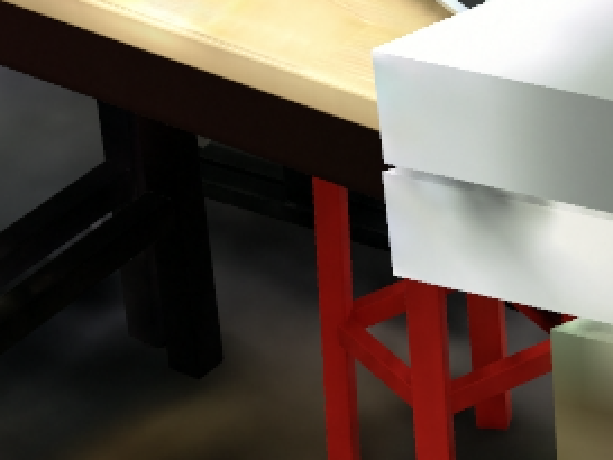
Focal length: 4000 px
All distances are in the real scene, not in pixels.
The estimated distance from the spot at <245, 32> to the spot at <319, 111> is 0.11 metres.
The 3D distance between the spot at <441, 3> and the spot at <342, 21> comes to 0.10 metres.
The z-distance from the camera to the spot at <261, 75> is 3.63 metres.
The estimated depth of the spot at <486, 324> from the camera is 4.62 metres.
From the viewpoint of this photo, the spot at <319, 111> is 3.60 metres away.
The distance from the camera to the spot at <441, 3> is 3.63 metres.
